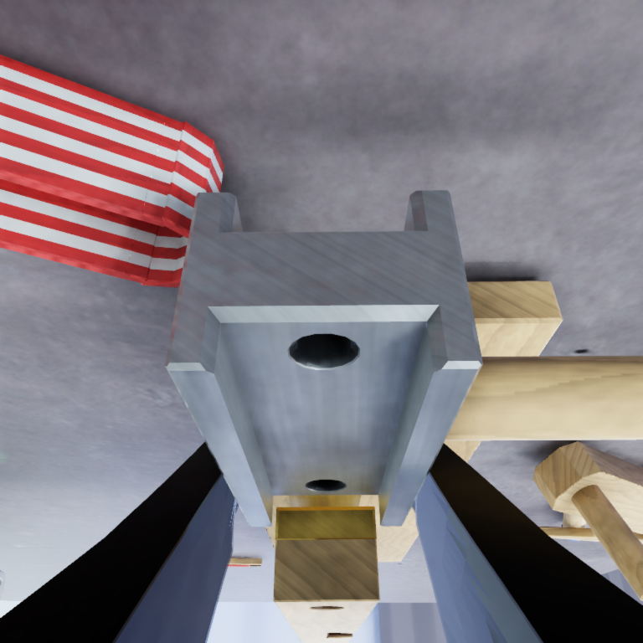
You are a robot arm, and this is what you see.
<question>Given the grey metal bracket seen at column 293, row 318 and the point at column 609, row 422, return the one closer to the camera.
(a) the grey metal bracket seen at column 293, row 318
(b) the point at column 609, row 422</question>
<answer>a</answer>
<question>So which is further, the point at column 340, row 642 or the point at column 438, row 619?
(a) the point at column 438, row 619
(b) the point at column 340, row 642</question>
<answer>a</answer>
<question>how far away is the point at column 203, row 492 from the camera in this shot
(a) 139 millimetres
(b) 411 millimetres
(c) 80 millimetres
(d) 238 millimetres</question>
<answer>c</answer>
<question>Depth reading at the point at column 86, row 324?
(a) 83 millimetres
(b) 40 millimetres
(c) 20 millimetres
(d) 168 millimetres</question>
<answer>d</answer>
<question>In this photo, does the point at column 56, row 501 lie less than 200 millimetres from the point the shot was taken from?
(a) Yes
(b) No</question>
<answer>b</answer>
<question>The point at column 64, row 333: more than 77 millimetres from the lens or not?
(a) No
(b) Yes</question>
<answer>b</answer>
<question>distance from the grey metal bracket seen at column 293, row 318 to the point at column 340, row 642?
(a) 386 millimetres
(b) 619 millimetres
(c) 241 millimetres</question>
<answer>c</answer>
